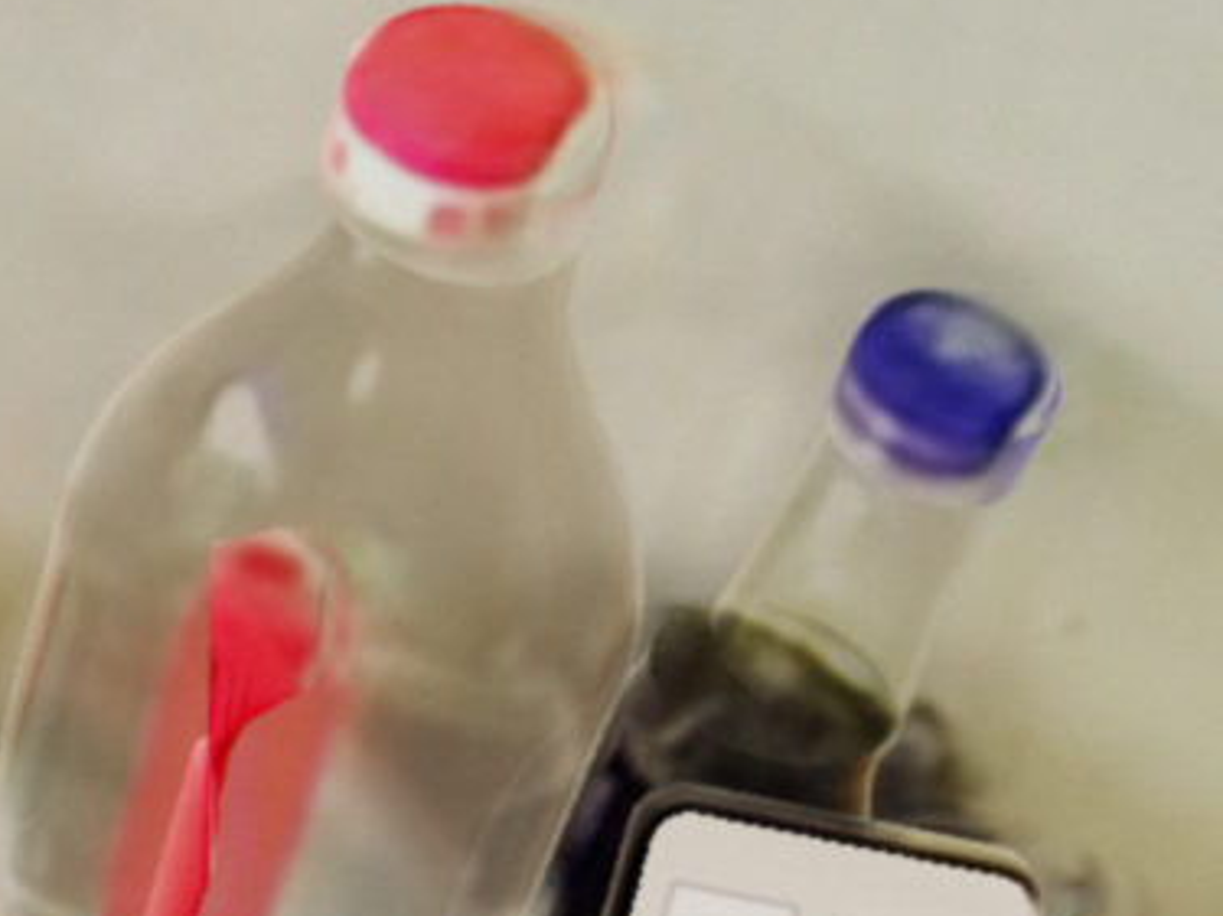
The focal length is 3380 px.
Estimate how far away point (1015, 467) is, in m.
0.545
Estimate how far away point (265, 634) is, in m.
0.476
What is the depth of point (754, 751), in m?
0.578
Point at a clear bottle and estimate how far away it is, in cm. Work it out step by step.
Location: (383, 806)
Edges: (3, 729), (544, 871)
Size in the image = sqrt((544 - 3)^2 + (871 - 729)^2) = 559 px
Physical size ≈ 9.2 cm
Depth = focal length * physical size / size in the image = 3380 * 9.2 / 559 = 55.6 cm
